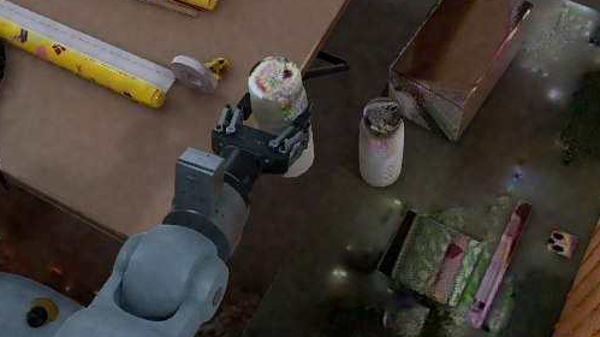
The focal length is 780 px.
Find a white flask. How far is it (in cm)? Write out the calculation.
Position in the image: (275, 108)
Edge pixels: (251, 101), (305, 89)
Size in pixels = sqrt((305 - 251)^2 + (101 - 89)^2) = 55 px
True size ≈ 6.3 cm
Distance from the camera = focal length * true size / size in pixels = 780 * 6.3 / 55 = 89.3 cm
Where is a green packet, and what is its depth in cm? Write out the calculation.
Position in the image: (433, 266)
Edge pixels: (392, 238), (468, 277)
Size in pixels = sqrt((468 - 392)^2 + (277 - 238)^2) = 85 px
True size ≈ 13.3 cm
Distance from the camera = focal length * true size / size in pixels = 780 * 13.3 / 85 = 122.0 cm
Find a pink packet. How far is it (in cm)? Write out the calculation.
Position in the image: (476, 315)
Edge pixels: (471, 326), (526, 202)
Size in pixels = sqrt((526 - 471)^2 + (326 - 202)^2) = 136 px
True size ≈ 22.3 cm
Distance from the camera = focal length * true size / size in pixels = 780 * 22.3 / 136 = 127.9 cm
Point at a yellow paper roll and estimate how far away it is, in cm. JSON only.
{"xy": [89, 57], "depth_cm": 114.1}
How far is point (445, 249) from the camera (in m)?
1.239
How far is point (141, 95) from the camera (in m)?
1.104
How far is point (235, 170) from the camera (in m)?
0.806
